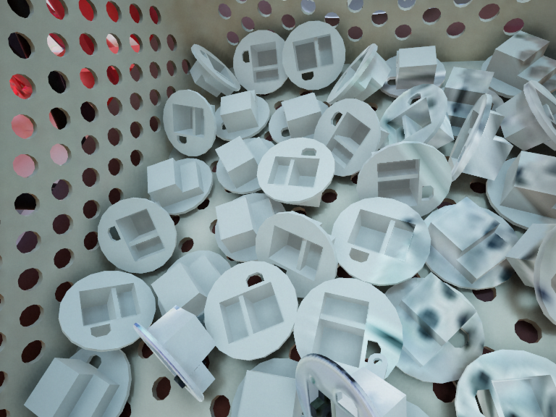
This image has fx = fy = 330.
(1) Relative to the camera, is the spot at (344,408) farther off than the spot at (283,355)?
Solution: no
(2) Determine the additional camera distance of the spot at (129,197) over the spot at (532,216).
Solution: 40 millimetres
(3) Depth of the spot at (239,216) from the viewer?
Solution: 131 millimetres
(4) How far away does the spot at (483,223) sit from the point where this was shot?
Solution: 108 millimetres
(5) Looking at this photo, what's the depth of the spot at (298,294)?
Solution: 122 millimetres
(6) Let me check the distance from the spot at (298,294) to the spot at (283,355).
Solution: 22 millimetres
